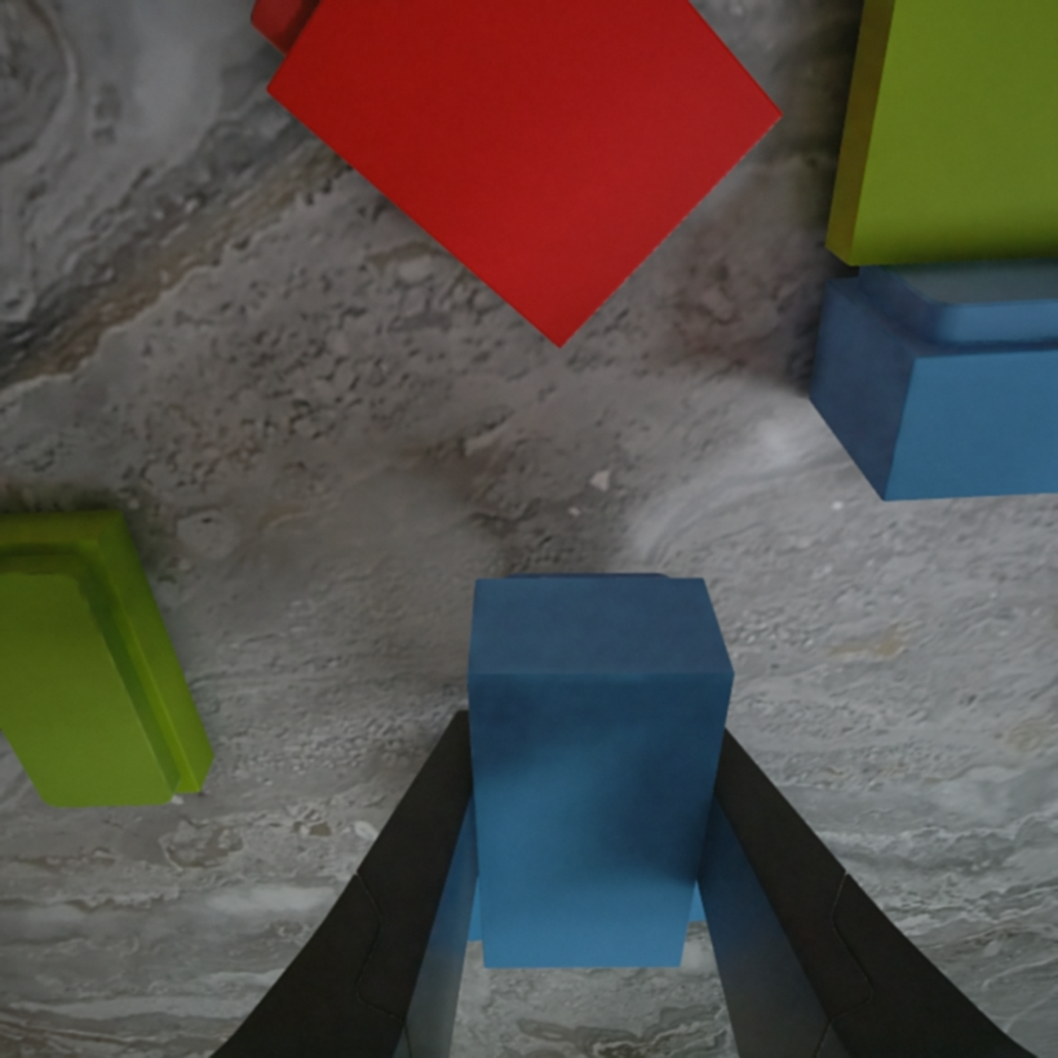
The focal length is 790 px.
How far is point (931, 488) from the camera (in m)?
0.099
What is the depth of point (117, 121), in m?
0.104
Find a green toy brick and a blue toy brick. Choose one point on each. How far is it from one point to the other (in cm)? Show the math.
Green toy brick: pixel (132, 699), depth ≈ 14.4 cm
Blue toy brick: pixel (619, 660), depth ≈ 9.5 cm
Offset across the image ≈ 8.5 cm
Depth offset = 14.4 - 9.5 = 4.9 cm
Total distance = √(offset across the image² + depth offset²) = √(8.5² + 4.9²) = 9.8 cm
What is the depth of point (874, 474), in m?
0.102
